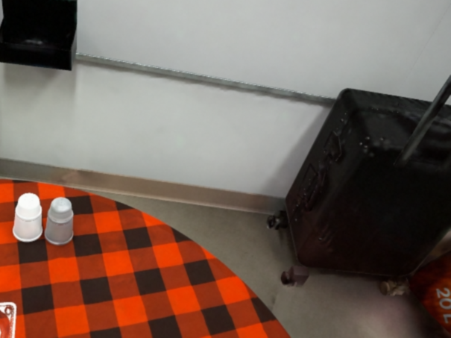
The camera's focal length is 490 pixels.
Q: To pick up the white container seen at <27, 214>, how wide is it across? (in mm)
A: 37mm
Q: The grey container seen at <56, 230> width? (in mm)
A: 37mm
